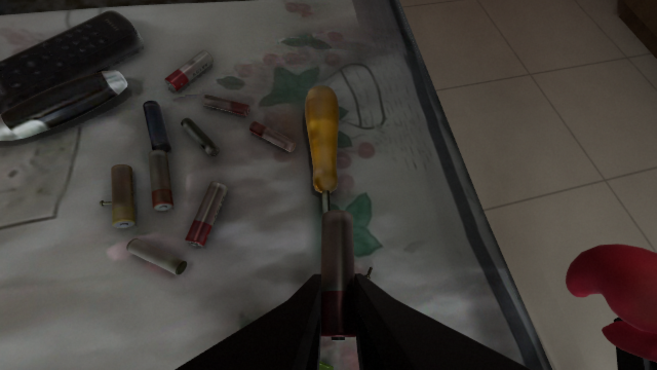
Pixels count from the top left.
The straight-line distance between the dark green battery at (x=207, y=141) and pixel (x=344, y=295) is 19.0 centimeters.
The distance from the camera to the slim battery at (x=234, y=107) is 25.9 centimeters.
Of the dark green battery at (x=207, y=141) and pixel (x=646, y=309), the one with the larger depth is the dark green battery at (x=207, y=141).
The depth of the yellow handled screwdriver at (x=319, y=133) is 23.4 centimeters.
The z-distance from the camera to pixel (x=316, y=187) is 22.6 centimeters.
